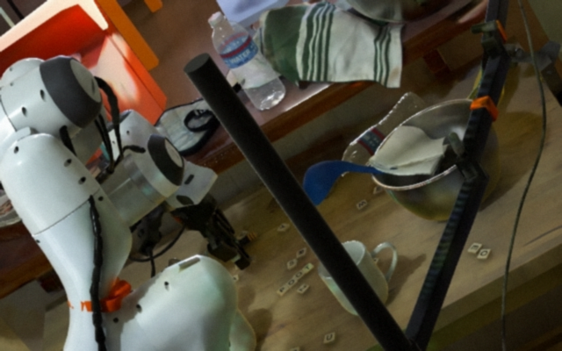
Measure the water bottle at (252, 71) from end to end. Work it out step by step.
Physical size ~ 18.6 cm
Endpoints: (219, 22), (275, 105)
Size in pixels = sqrt((275 - 219)**2 + (105 - 22)**2) = 100 px
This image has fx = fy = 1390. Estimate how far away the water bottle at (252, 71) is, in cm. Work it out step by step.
Distance = focal length * physical size / size in pixels = 1390 * 18.6 / 100 = 258.5 cm
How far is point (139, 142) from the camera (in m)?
2.219
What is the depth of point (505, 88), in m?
2.471
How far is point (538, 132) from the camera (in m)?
2.303
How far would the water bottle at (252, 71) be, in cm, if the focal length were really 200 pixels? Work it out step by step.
Distance = focal length * physical size / size in pixels = 200 * 18.6 / 100 = 37.2 cm
